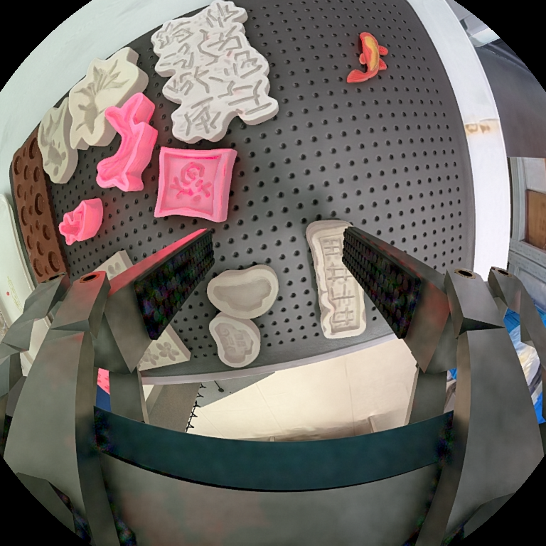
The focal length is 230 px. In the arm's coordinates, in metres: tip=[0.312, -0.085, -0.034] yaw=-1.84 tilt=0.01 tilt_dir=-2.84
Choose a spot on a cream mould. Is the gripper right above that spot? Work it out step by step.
Cream mould: at (90, 129)
Going straight down, the gripper lands at: (278, 225)
Error right in the image ~ -0.175 m
Error up in the image ~ 0.114 m
Image right, in the arm's axes = (cos(yaw), sin(yaw)) = (cos(-1.84), sin(-1.84)) = (-0.266, -0.964)
Image up, in the arm's axes = (-sin(yaw), cos(yaw)) = (0.964, -0.266)
Move = error right * image right + error up * image up = -0.175 * (-0.266, -0.964) + 0.114 * (0.964, -0.266) = (0.156, 0.138) m
Target = tip + move = (0.312, -0.085) + (0.156, 0.138) = (0.468, 0.053) m
Distance to move = sqrt(0.156**2 + 0.138**2) = 0.208 m
Lined up (within 0.02 m)? 0.208 >= 0.02, so no
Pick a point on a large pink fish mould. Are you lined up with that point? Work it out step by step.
Large pink fish mould: at (138, 143)
Going straight down, the gripper lands at: (278, 225)
Error right in the image ~ -0.109 m
Error up in the image ~ 0.081 m
Image right, in the arm's axes = (cos(yaw), sin(yaw)) = (cos(-1.84), sin(-1.84)) = (-0.266, -0.964)
Image up, in the arm's axes = (-sin(yaw), cos(yaw)) = (0.964, -0.266)
Move = error right * image right + error up * image up = -0.109 * (-0.266, -0.964) + 0.081 * (0.964, -0.266) = (0.107, 0.084) m
Target = tip + move = (0.312, -0.085) + (0.107, 0.084) = (0.419, -0.001) m
Distance to move = sqrt(0.107**2 + 0.084**2) = 0.136 m
Lined up (within 0.02 m)? 0.136 >= 0.02, so no
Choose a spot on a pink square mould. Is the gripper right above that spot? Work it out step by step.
Pink square mould: at (186, 187)
Going straight down, the gripper lands at: (278, 225)
Error right in the image ~ -0.073 m
Error up in the image ~ 0.037 m
Image right, in the arm's axes = (cos(yaw), sin(yaw)) = (cos(-1.84), sin(-1.84)) = (-0.266, -0.964)
Image up, in the arm's axes = (-sin(yaw), cos(yaw)) = (0.964, -0.266)
Move = error right * image right + error up * image up = -0.073 * (-0.266, -0.964) + 0.037 * (0.964, -0.266) = (0.055, 0.061) m
Target = tip + move = (0.312, -0.085) + (0.055, 0.061) = (0.367, -0.024) m
Distance to move = sqrt(0.055**2 + 0.061**2) = 0.082 m
Lined up (within 0.02 m)? 0.082 >= 0.02, so no
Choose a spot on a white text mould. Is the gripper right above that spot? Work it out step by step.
White text mould: at (211, 53)
Going straight down, the gripper lands at: (278, 225)
Error right in the image ~ -0.052 m
Error up in the image ~ 0.159 m
Image right, in the arm's axes = (cos(yaw), sin(yaw)) = (cos(-1.84), sin(-1.84)) = (-0.266, -0.964)
Image up, in the arm's axes = (-sin(yaw), cos(yaw)) = (0.964, -0.266)
Move = error right * image right + error up * image up = -0.052 * (-0.266, -0.964) + 0.159 * (0.964, -0.266) = (0.167, 0.008) m
Target = tip + move = (0.312, -0.085) + (0.167, 0.008) = (0.479, -0.077) m
Distance to move = sqrt(0.167**2 + 0.008**2) = 0.167 m
Lined up (within 0.02 m)? 0.167 >= 0.02, so no
